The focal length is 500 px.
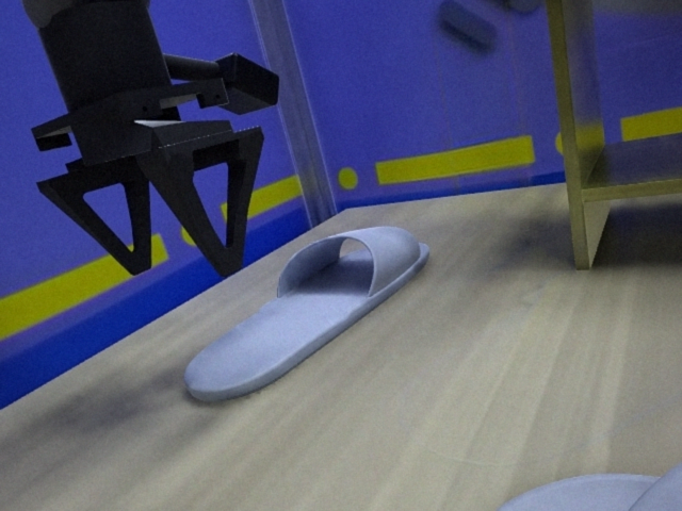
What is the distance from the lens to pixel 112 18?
247mm

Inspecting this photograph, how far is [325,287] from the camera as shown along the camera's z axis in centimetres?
43.1

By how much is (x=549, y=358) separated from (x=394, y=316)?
0.121 m

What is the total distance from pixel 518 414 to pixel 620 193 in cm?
17.9

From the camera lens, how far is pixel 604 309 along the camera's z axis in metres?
0.299

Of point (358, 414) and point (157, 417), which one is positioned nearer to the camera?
point (358, 414)

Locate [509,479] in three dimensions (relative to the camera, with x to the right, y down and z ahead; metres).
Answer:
(0.066, 0.087, 0.196)

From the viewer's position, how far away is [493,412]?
0.775 feet

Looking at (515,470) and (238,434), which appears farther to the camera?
(238,434)

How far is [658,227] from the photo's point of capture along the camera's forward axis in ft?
1.302

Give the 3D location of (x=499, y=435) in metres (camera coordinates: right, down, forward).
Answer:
(0.069, 0.079, 0.221)

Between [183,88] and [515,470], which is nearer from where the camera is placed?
[515,470]

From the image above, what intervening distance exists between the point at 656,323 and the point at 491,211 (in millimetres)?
300

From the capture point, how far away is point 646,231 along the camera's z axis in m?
0.395

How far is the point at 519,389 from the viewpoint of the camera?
24.8cm

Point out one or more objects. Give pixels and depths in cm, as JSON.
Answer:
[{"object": "wooden shoe rack", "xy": [578, 111], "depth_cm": 33.9}, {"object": "light grey blue slipper", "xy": [324, 295], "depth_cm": 41.4}]

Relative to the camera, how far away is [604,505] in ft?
0.539

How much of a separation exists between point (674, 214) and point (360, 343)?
0.940 ft
